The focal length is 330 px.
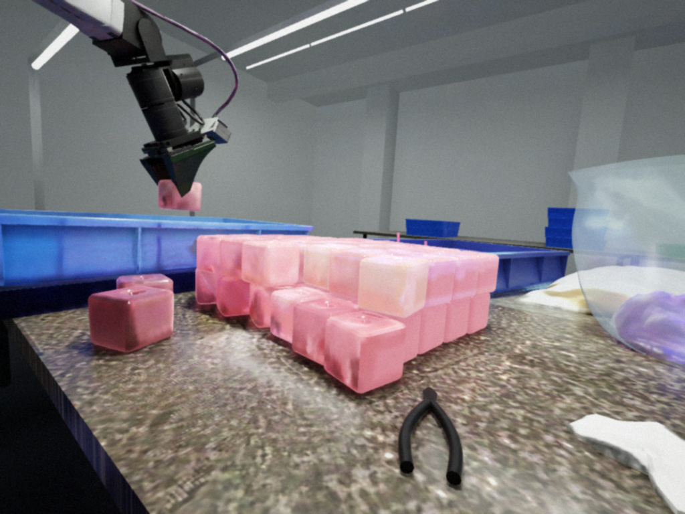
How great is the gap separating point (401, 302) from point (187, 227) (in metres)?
0.409

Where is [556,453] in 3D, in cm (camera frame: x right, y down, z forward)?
(14.1, 13.0, 21.9)

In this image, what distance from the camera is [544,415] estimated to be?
264 mm

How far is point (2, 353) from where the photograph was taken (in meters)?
1.503

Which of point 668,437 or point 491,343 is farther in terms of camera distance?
point 491,343

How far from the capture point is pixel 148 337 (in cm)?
34.5

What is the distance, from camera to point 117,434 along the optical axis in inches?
8.38

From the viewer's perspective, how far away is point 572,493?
0.187 meters

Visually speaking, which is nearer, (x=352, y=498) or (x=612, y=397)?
(x=352, y=498)

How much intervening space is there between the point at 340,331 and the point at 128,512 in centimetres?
17.4

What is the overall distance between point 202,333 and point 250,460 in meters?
0.227

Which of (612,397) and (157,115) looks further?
(157,115)

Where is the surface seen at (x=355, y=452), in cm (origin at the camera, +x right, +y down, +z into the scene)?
(0.8, 12.3, 20.9)

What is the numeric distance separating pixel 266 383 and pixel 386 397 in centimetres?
10.3

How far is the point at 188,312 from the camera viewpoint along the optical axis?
0.470 metres

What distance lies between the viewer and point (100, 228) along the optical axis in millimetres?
471

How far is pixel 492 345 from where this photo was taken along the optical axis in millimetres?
410

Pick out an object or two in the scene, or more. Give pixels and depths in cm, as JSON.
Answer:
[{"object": "black snips", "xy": [404, 431], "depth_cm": 22.0}, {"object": "pink cube", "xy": [167, 187], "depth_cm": 59.5}, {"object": "white scrap", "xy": [624, 438], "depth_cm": 22.5}]
